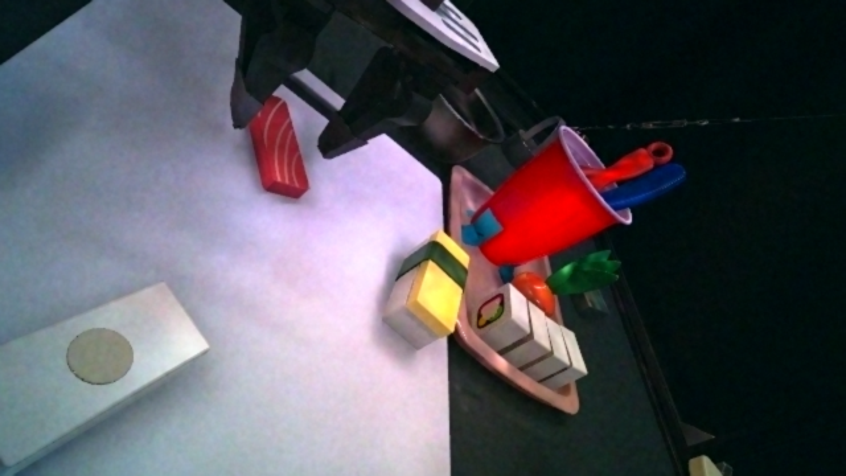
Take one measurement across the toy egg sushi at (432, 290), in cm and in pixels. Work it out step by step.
Actual span ≈ 4.5 cm
Opposite edges: (396, 278), (459, 300)
Span in the image = √((459 - 396)² + (300 - 278)²) = 67 px
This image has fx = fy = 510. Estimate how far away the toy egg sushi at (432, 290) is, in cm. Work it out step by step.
Distance from the camera = focal length × actual span / span in the image = 510 × 4.5 / 67 = 34.3 cm
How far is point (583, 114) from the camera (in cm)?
93.3
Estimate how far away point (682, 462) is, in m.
0.524
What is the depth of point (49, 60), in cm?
23.4
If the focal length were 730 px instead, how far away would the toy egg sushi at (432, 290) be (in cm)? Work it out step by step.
Distance from the camera = focal length × actual span / span in the image = 730 × 4.5 / 67 = 49.0 cm
